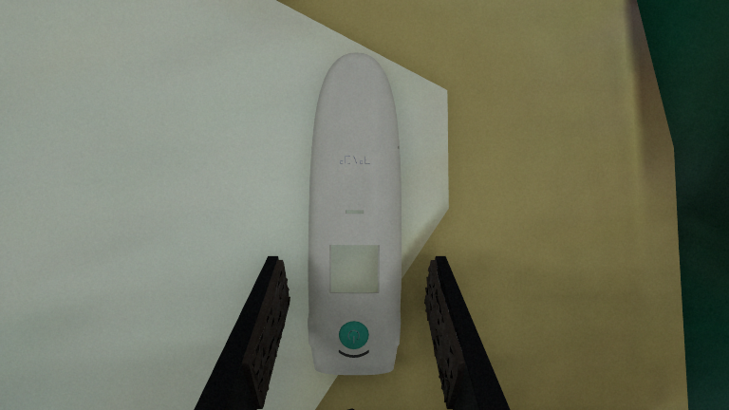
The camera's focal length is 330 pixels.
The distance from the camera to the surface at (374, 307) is 5.2 inches.
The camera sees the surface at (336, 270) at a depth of 5.6 inches.
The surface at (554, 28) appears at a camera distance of 5.7 inches.
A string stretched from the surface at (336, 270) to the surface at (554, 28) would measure 5.7 inches.
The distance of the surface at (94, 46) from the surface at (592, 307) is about 9.6 inches.
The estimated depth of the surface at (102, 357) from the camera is 5.6 inches.
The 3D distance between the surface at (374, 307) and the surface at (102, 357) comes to 4.8 inches.
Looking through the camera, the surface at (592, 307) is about 5.7 inches away.
